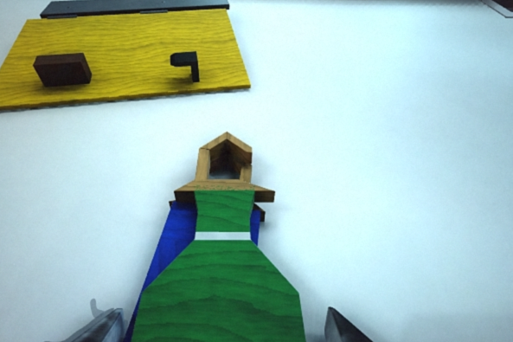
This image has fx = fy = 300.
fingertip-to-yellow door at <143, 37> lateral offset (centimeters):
left: 6.5
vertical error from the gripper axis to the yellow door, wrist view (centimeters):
up: 9.9
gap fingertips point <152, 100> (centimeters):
13.4
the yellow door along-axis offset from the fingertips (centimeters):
16.2
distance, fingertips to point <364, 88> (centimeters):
16.3
